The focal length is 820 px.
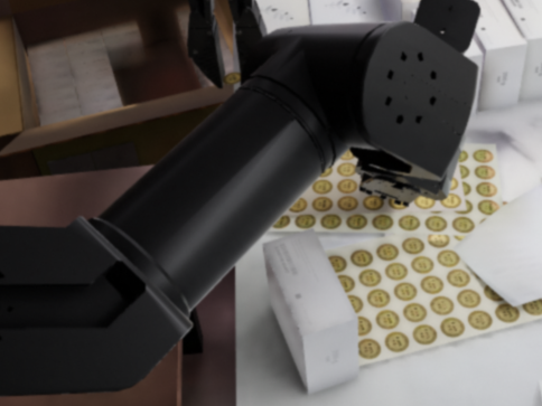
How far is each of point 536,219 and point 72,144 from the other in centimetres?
136.1

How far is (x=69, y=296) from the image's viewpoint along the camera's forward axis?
0.39m

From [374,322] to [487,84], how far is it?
1.062 ft

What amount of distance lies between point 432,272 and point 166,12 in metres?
1.75

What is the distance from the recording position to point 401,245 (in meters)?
0.80

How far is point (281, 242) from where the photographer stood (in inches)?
27.61

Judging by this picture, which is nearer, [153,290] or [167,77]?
[153,290]

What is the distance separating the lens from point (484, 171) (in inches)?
33.60

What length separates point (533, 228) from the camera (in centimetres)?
79.2

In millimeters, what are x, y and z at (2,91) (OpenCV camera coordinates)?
(-645, -270, 1985)

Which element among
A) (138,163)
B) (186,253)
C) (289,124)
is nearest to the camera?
(186,253)

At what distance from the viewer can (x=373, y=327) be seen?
0.73 metres

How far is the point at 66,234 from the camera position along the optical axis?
1.274 ft

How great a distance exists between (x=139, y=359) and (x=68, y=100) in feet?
5.96

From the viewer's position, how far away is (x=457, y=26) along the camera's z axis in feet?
2.09

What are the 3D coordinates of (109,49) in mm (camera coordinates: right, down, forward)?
(-448, -426, 2271)

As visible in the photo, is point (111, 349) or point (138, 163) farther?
point (138, 163)
